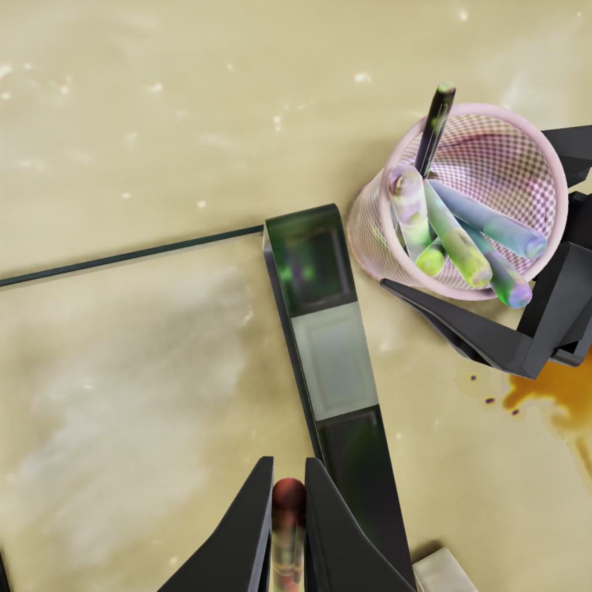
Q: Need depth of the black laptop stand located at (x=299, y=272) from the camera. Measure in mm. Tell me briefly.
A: About 146 millimeters.
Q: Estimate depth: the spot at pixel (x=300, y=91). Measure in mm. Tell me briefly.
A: Depth: 283 millimeters.
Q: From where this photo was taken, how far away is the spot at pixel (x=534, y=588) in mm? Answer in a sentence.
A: The depth is 310 millimeters.
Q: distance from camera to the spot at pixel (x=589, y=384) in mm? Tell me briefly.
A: Roughly 309 millimeters from the viewpoint.
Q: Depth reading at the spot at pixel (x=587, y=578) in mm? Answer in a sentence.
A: I'd say 314 millimeters.
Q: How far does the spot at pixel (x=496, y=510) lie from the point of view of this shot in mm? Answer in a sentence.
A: It's 306 millimeters away.
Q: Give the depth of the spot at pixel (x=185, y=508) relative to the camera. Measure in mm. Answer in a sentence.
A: Its depth is about 286 millimeters.
